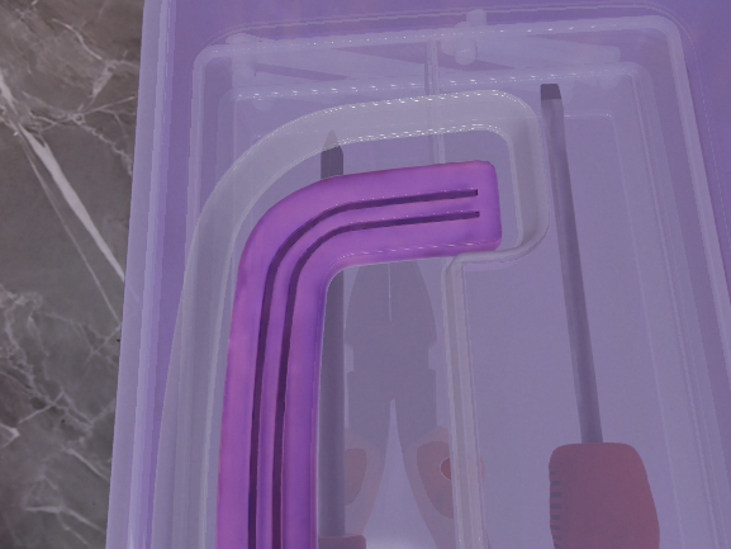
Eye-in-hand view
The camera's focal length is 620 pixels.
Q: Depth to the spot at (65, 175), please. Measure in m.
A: Roughly 0.268m.
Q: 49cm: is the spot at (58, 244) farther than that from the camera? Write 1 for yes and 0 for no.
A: 0
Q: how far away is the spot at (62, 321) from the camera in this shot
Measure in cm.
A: About 25.2cm from the camera.
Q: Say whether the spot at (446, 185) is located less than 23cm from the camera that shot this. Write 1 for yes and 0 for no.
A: 1
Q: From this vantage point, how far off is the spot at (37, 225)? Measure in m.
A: About 0.263m from the camera.
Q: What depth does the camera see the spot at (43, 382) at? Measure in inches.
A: Roughly 9.7in.
